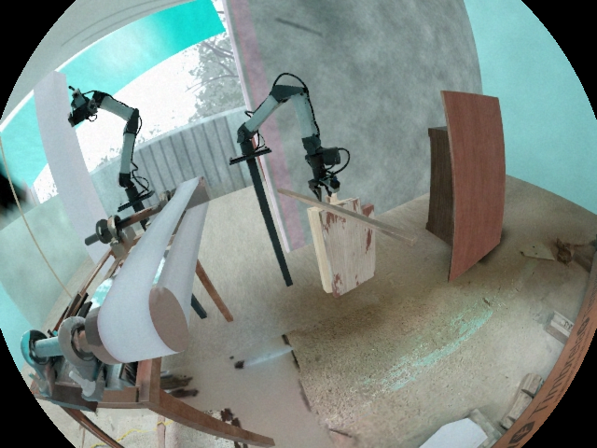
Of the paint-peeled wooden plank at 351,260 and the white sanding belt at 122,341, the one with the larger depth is the paint-peeled wooden plank.
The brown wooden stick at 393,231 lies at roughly 659 millimetres from the camera.
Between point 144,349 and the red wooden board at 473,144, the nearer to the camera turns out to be point 144,349.
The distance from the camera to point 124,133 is 760 millimetres.
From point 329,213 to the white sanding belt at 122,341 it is 881 millimetres.
